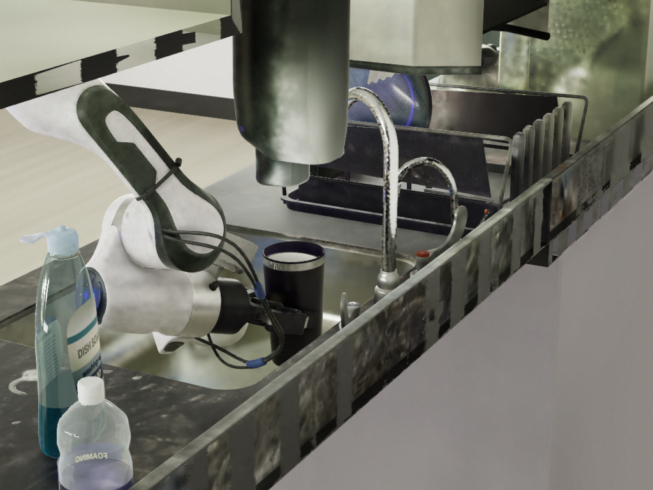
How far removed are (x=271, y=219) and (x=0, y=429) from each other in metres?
0.785

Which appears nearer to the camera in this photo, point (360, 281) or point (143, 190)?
point (143, 190)

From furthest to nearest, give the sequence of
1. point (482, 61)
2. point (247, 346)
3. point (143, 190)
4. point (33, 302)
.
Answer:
point (482, 61)
point (247, 346)
point (33, 302)
point (143, 190)

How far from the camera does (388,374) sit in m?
1.653

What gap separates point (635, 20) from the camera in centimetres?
255.2

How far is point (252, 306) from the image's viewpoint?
1849 mm

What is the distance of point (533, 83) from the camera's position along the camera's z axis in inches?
105.54

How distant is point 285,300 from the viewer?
6.231 feet

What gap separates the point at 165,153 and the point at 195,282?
19.8cm

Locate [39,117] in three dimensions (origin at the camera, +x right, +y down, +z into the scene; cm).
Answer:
(-33.7, -14.9, 163.4)

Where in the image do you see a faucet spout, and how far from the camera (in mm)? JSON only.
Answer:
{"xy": [388, 159], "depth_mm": 1714}

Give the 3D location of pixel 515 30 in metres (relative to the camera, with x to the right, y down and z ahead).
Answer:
(0.270, -0.307, 1.991)

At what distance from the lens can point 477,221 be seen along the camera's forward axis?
6.977 ft

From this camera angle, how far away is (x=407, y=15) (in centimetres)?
171.4

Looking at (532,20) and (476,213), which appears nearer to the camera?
(532,20)

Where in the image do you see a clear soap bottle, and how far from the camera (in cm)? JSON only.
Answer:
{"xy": [71, 319], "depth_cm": 140.8}

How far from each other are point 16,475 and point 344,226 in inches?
34.53

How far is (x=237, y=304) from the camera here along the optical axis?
6.001 feet

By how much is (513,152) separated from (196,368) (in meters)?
0.561
